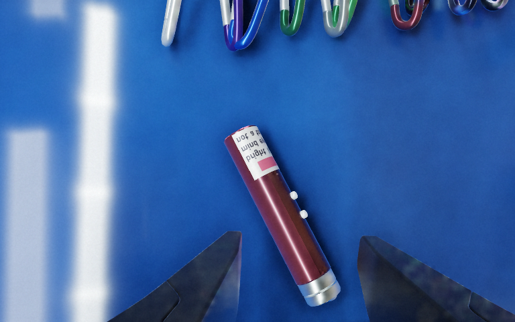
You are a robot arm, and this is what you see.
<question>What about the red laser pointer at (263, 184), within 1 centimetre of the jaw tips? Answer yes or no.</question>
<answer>no</answer>
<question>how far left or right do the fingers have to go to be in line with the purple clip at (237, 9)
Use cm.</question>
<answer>2.0 centimetres to the left</answer>
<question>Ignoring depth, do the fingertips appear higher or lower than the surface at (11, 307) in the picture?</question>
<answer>higher</answer>
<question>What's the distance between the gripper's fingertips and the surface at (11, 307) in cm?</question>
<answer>9.7 centimetres</answer>
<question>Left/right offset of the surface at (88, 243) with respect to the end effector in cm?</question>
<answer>7.0 centimetres to the left</answer>
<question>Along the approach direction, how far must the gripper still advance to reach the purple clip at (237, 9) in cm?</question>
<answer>4.8 centimetres</answer>
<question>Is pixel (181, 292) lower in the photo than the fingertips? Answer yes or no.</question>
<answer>yes</answer>
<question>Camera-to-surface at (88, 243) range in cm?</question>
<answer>12.9 centimetres</answer>
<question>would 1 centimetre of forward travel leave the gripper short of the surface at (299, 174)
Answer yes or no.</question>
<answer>yes</answer>
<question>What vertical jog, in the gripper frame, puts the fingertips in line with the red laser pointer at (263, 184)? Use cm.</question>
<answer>1.3 centimetres up</answer>
